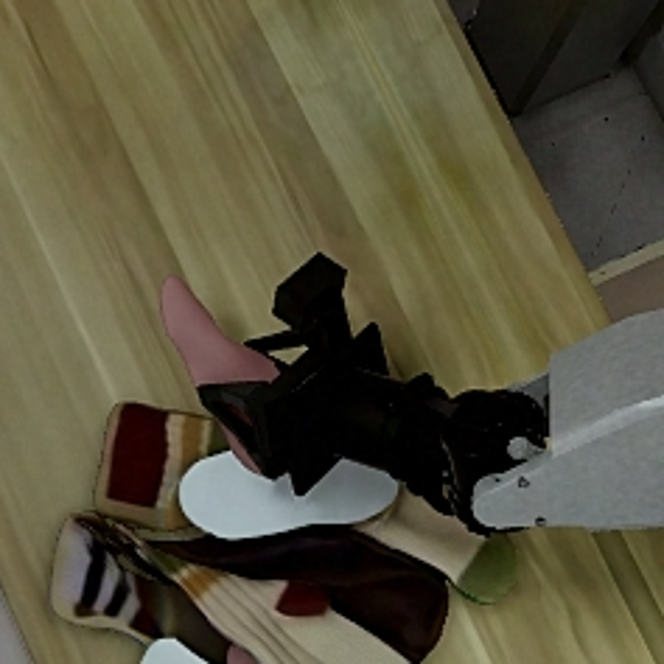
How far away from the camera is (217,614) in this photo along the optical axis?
116.4cm

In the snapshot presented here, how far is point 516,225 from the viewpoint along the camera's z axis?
1.26m

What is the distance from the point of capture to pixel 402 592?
3.952 feet

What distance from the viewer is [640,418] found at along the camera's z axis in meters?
0.90

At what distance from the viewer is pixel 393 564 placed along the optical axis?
120.6cm

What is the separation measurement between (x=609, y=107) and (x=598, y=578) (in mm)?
739

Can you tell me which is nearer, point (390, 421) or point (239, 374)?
point (390, 421)

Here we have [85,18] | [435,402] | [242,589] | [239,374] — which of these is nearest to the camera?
[435,402]

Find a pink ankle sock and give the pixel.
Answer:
[180, 309]

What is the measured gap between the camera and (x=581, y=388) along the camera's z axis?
936 millimetres

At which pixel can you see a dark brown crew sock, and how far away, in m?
(317, 556), 1.204 m

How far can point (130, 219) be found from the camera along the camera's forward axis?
48.97 inches

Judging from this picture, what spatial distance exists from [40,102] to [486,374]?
39.9cm

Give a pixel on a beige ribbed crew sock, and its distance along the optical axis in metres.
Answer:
[284, 623], 1.179 metres

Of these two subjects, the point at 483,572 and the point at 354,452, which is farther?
the point at 483,572

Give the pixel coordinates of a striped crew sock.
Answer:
(163, 452)

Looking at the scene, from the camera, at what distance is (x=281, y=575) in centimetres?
119.9

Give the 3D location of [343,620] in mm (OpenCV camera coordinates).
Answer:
(8, 205, 1194)

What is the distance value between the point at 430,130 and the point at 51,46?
0.30m

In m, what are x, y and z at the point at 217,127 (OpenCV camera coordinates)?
(-0.088, -0.157, 1.259)

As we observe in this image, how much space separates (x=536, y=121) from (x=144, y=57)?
0.66 m
